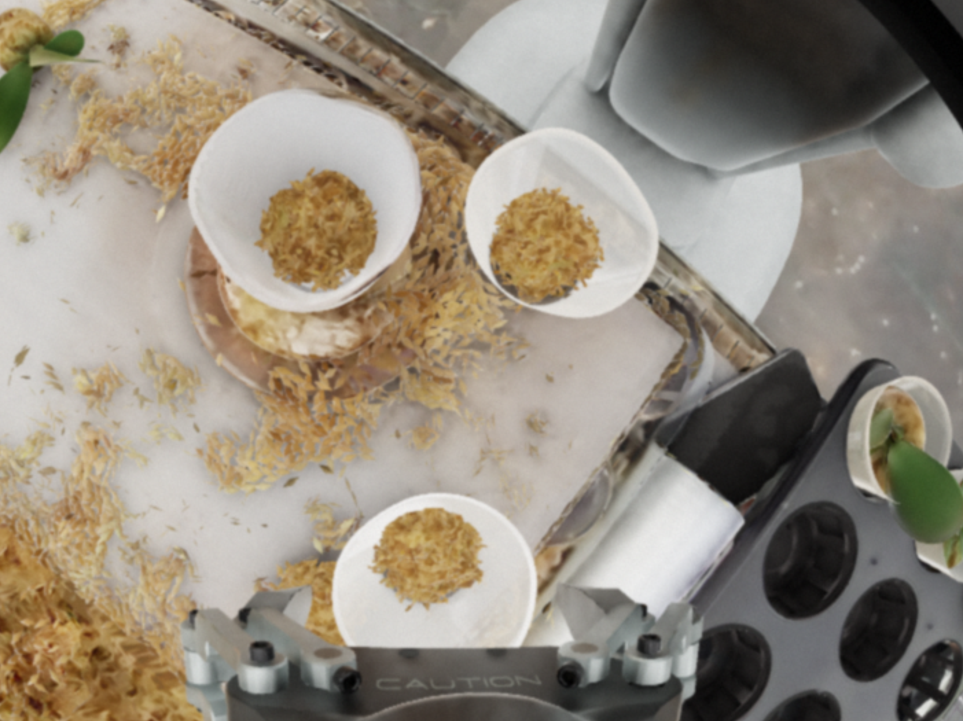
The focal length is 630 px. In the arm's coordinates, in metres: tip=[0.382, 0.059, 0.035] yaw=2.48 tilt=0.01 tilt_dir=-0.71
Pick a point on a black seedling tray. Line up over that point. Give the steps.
Black seedling tray: pixel (796, 578)
Going straight down, the gripper lands at: (430, 560)
Error right in the picture ≈ 0.253 m
Error up in the picture ≈ -0.049 m
Picture right, in the arm's axes = (cos(yaw), sin(yaw)) = (cos(2.48), sin(2.48)) = (-0.789, 0.614)
Picture up, in the arm's axes = (-sin(yaw), cos(yaw)) = (-0.614, -0.789)
Move = error right × picture right + error up × picture up = 0.253 × (-0.789, 0.614) + (-0.049) × (-0.614, -0.789) = (-0.170, 0.194) m
New position = tip + move = (0.382, 0.059) + (-0.170, 0.194) = (0.212, 0.253) m
Length of the move = √((-0.170)² + 0.194²) = 0.258 m
Lined up before the move (within 0.02 m)? 0.258 ≥ 0.02, so no
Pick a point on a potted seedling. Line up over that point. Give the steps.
Potted seedling: pixel (882, 438)
Going straight down, the gripper lands at: (430, 560)
Error right in the picture ≈ 0.267 m
Error up in the picture ≈ 0.048 m
Picture right, in the arm's axes = (cos(yaw), sin(yaw)) = (cos(2.48), sin(2.48)) = (-0.789, 0.614)
Picture up, in the arm's axes = (-sin(yaw), cos(yaw)) = (-0.614, -0.789)
Move = error right × picture right + error up × picture up = 0.267 × (-0.789, 0.614) + 0.048 × (-0.614, -0.789) = (-0.240, 0.126) m
New position = tip + move = (0.382, 0.059) + (-0.240, 0.126) = (0.142, 0.185) m
Length of the move = √((-0.240)² + 0.126²) = 0.271 m
Lined up before the move (within 0.02 m)? 0.271 ≥ 0.02, so no
